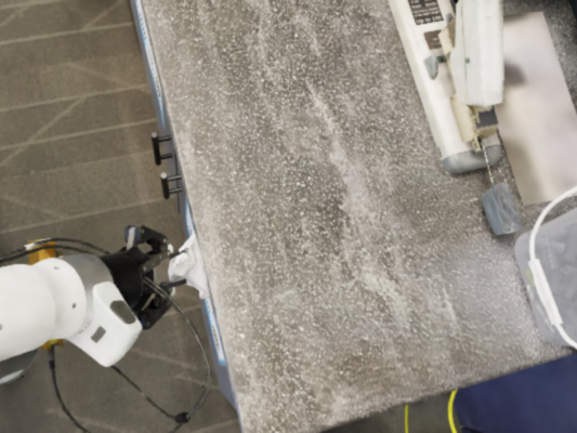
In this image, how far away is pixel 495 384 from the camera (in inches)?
54.10

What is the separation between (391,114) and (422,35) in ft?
0.39

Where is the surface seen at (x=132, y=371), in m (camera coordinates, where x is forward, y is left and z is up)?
(1.485, 0.399, -0.398)

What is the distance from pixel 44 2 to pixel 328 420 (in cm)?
148.9

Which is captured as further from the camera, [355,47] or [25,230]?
[25,230]

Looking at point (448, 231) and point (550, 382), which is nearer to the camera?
point (448, 231)

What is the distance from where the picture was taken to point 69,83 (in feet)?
5.32

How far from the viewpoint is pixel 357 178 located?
78.0 centimetres

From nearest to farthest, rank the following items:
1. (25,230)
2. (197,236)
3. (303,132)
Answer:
1. (197,236)
2. (303,132)
3. (25,230)

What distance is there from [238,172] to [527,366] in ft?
1.47

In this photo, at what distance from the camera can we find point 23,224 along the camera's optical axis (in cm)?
151.5

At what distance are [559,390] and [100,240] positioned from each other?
1132 mm

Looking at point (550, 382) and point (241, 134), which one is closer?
point (241, 134)

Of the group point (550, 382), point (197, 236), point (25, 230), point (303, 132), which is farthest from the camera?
point (25, 230)

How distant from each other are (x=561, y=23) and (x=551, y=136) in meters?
0.19

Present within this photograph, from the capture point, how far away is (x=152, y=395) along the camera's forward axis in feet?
4.86

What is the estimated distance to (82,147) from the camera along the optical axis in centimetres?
158.9

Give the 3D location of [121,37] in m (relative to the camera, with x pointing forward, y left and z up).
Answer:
(1.681, 0.484, 0.520)

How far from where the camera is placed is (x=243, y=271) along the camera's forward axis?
2.384 ft

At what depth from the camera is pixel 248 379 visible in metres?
0.70

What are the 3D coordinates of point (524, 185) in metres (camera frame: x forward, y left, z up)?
(0.816, -0.326, 0.043)

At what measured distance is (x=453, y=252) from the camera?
2.557 feet

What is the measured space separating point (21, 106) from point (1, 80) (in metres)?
0.09
